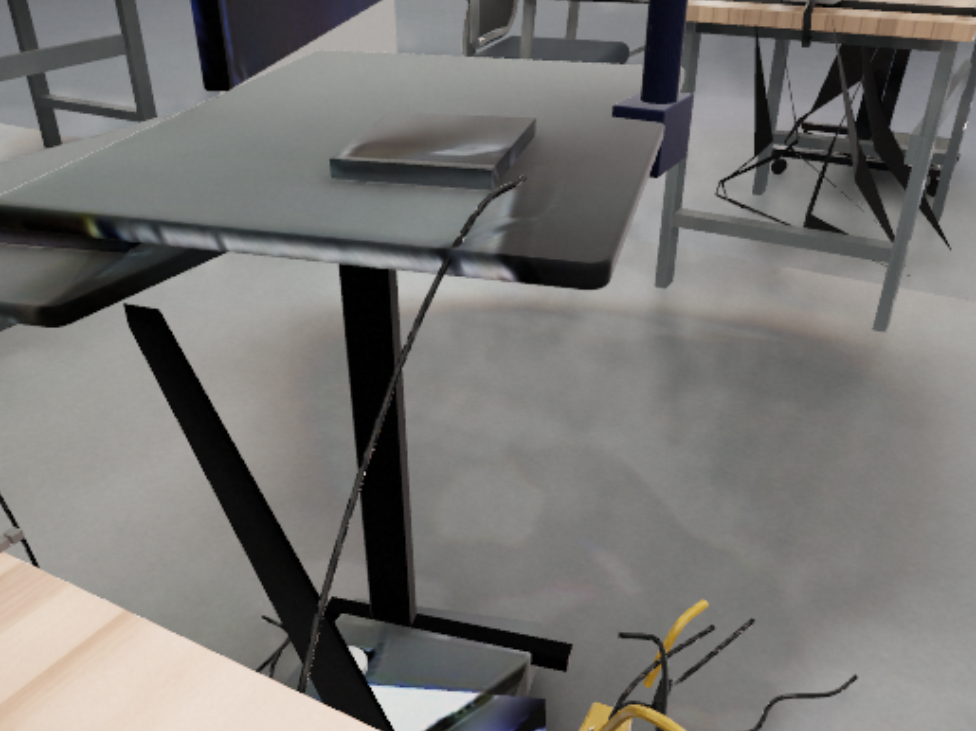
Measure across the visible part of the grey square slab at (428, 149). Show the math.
Real size ~ 13.6 cm
Endpoints: (347, 145), (520, 154)
Apparent size = sqrt((520 - 347)**2 + (154 - 145)**2) = 173 px
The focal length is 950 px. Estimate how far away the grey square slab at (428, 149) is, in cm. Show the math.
Depth = focal length * real size / apparent size = 950 * 13.6 / 173 = 74.7 cm
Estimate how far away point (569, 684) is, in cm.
158.5
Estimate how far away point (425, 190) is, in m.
0.686
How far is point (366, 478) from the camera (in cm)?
141.1
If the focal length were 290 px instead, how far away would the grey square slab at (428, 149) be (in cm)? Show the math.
Depth = focal length * real size / apparent size = 290 * 13.6 / 173 = 22.8 cm
